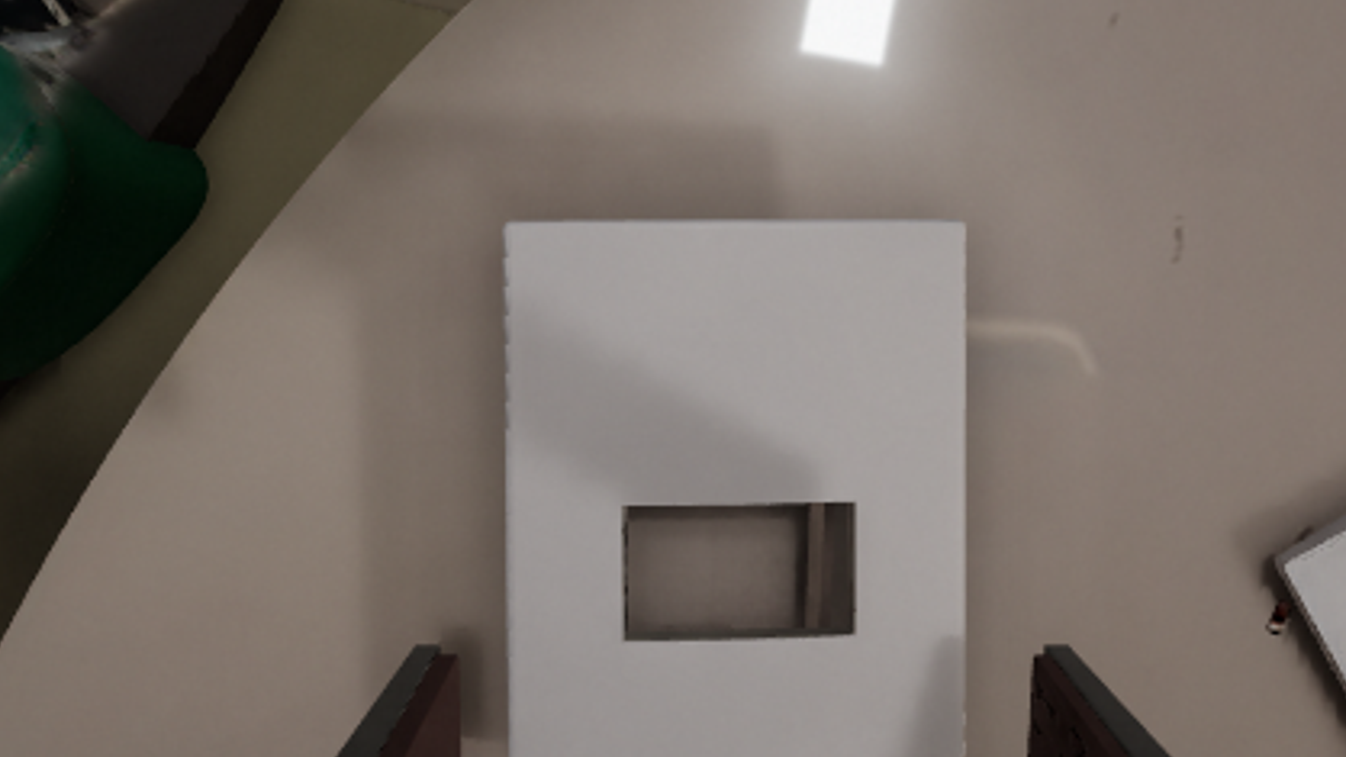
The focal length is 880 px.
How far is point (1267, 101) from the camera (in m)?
0.18
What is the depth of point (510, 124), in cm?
18.3
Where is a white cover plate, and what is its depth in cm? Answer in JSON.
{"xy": [842, 362], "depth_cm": 15.1}
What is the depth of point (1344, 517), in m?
0.18
